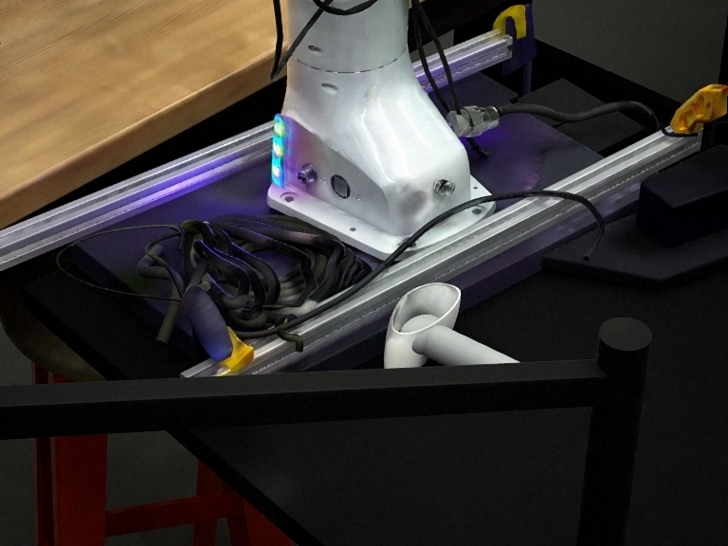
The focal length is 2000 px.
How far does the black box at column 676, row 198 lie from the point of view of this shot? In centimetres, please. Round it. approx. 182 cm
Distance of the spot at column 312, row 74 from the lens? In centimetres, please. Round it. approx. 180 cm
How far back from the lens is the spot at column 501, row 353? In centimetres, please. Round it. approx. 174 cm
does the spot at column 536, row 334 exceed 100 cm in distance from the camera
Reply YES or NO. YES
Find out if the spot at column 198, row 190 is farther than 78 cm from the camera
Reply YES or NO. YES
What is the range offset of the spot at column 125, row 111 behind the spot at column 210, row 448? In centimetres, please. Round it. approx. 37 cm
